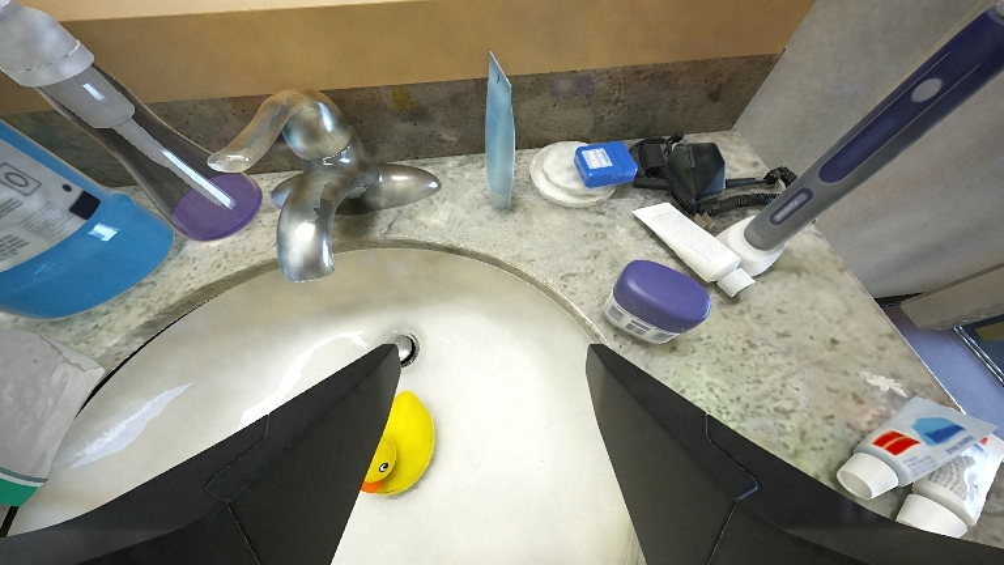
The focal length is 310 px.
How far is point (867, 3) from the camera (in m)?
0.279
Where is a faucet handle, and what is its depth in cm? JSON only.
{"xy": [319, 118], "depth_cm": 22.4}
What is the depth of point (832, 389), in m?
0.217
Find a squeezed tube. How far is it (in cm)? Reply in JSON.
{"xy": [922, 424], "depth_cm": 19.3}
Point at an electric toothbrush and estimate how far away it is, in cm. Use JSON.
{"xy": [940, 80], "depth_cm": 14.3}
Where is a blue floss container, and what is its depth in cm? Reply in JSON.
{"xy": [590, 164], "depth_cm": 28.6}
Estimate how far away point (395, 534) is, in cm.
27.4
